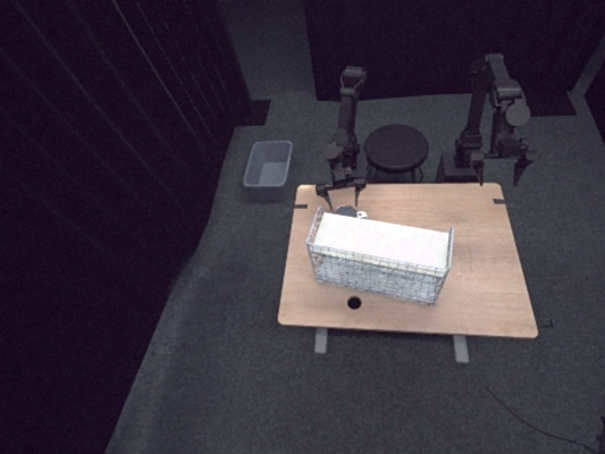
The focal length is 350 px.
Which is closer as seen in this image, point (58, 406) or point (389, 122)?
point (58, 406)

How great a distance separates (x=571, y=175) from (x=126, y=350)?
8.646ft

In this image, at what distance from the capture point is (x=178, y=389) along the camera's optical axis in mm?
1740

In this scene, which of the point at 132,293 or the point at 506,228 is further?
the point at 132,293

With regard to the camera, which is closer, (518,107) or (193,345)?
(518,107)

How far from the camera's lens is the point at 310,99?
9.365 feet

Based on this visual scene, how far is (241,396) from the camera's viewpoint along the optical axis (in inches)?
65.99

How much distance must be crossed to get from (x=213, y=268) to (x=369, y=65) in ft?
5.852

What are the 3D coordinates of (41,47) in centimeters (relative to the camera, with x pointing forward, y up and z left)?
(110.8, 56.2, 81.4)

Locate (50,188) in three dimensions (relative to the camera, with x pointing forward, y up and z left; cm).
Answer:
(120.0, 12.9, 85.2)

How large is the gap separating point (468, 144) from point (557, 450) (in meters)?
1.280

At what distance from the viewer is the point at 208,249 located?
2.182 meters

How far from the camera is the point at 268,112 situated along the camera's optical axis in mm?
2837

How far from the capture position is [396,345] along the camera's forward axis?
1.692m

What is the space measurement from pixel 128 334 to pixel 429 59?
2.503 m

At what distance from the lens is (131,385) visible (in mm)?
1668

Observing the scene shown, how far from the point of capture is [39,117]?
1131 mm
